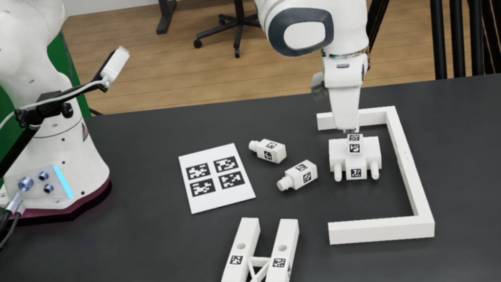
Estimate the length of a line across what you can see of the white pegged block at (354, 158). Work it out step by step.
Real size: about 10.0 cm
Endpoints: (329, 160), (381, 157)
Apparent size = sqrt((381 - 329)^2 + (160 - 157)^2) = 52 px
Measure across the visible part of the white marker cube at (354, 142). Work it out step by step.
Real size: about 4.1 cm
Endpoints: (354, 134), (354, 154)
Apparent size = 154 - 134 = 20 px
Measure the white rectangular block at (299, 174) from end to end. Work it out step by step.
Real size: about 8.7 cm
Endpoints: (277, 187), (316, 166)
Apparent size = sqrt((316 - 277)^2 + (187 - 166)^2) = 44 px
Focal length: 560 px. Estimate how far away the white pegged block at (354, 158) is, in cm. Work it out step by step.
Distance = focal length * real size / apparent size = 560 * 10.0 / 52 = 107.7 cm
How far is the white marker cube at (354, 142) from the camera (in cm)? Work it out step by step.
Distance = focal length * real size / apparent size = 560 * 4.1 / 20 = 114.8 cm
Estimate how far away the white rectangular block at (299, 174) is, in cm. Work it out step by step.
Distance = focal length * real size / apparent size = 560 * 8.7 / 44 = 110.7 cm
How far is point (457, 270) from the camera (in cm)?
86.9
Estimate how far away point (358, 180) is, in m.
1.093
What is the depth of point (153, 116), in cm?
143.4
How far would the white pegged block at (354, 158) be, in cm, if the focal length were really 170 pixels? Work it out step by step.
Distance = focal length * real size / apparent size = 170 * 10.0 / 52 = 32.7 cm
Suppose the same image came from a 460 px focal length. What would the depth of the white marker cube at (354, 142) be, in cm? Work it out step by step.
Distance = focal length * real size / apparent size = 460 * 4.1 / 20 = 94.3 cm
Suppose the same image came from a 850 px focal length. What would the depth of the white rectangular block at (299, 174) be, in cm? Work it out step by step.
Distance = focal length * real size / apparent size = 850 * 8.7 / 44 = 168.1 cm
